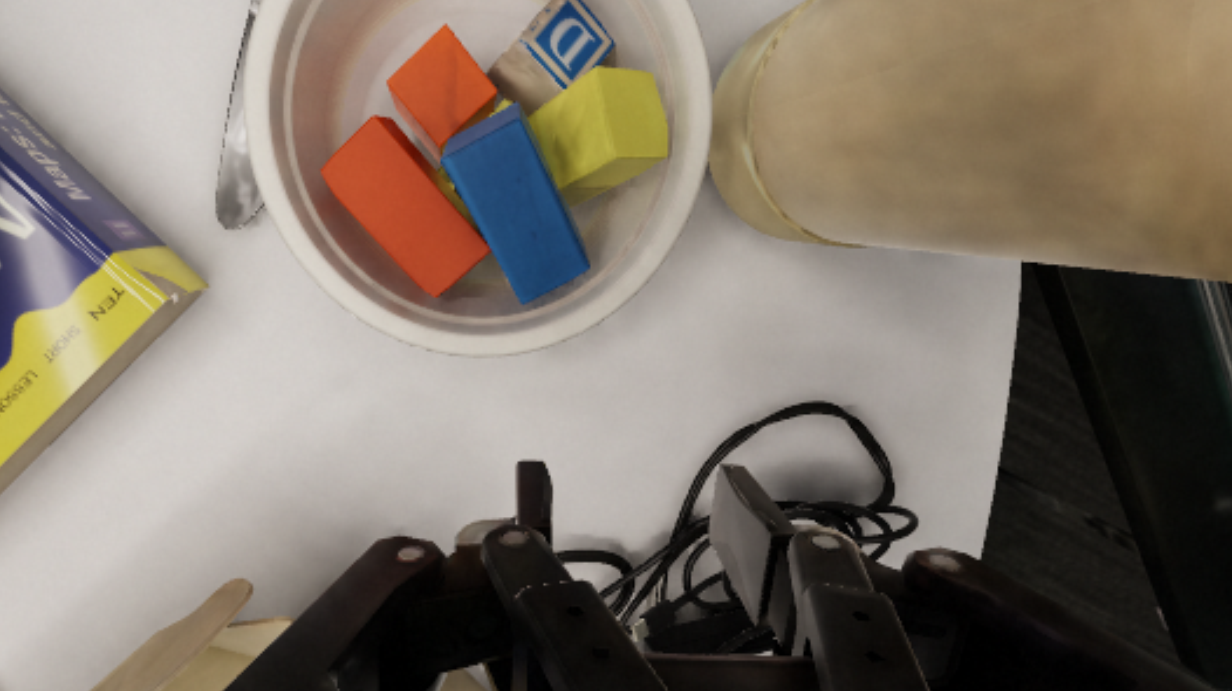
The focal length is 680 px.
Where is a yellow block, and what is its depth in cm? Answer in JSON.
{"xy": [586, 137], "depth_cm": 22.9}
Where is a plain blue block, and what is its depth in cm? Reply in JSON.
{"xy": [546, 254], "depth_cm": 24.4}
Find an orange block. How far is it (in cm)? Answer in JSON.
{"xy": [434, 90], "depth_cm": 24.1}
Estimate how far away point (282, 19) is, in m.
0.213
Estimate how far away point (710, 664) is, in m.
0.097
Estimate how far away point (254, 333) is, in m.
0.301
